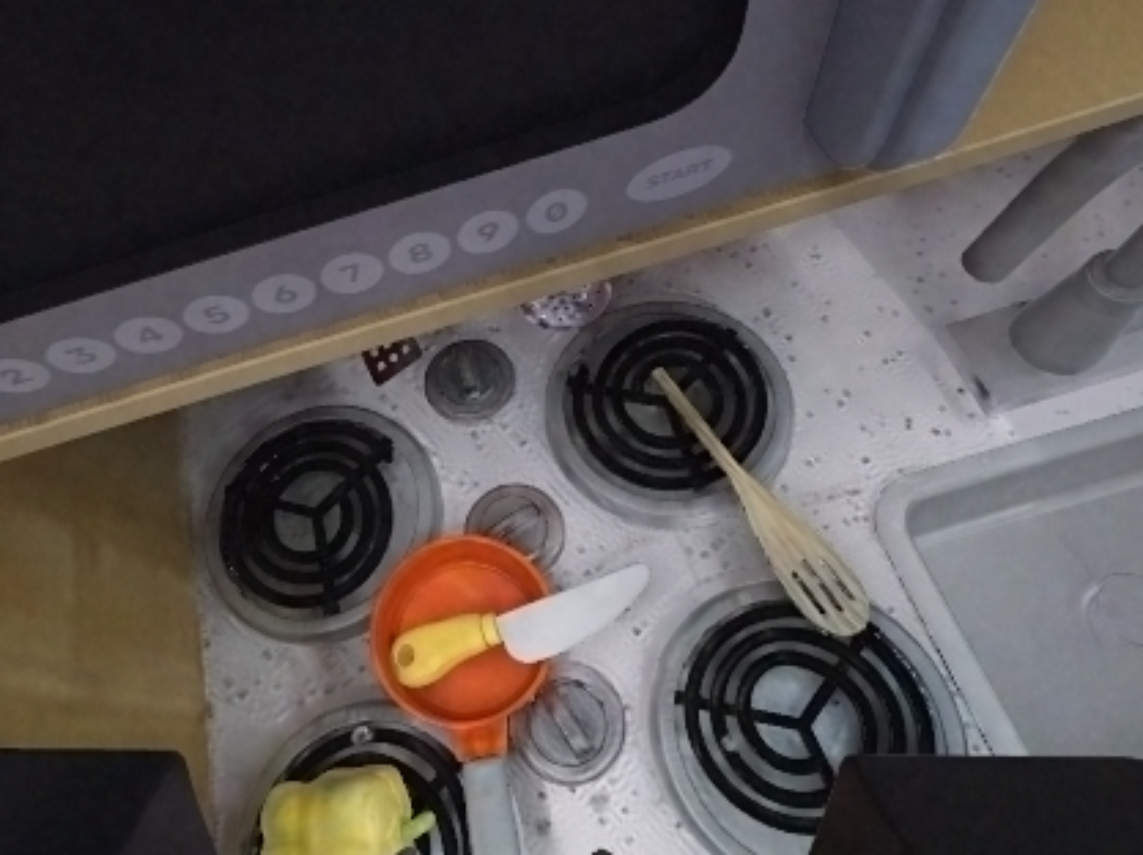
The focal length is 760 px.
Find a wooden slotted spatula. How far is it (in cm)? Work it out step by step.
Pixel: (788, 535)
Opposite edges: (651, 373), (859, 632)
Size in the image = √((859 − 651)² + (632 − 373)²) = 332 px
True size ≈ 15.6 cm
Distance from the camera = focal length × true size / size in the image = 760 × 15.6 / 332 = 35.7 cm
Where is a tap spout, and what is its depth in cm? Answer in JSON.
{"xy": [1029, 220], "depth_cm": 27.2}
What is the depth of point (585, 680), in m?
0.363
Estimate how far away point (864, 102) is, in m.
0.140
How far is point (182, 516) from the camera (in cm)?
43.4
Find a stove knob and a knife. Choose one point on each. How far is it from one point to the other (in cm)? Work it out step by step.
Stove knob: pixel (560, 735), depth ≈ 34.8 cm
Knife: pixel (428, 650), depth ≈ 35.3 cm
Difference in the image plane ≈ 7.1 cm
Depth difference = 35.3 − 34.8 = 0.5 cm
Straight-line distance = √(difference in the image plane² + depth difference²) = √(7.1² + 0.5²) = 7.1 cm
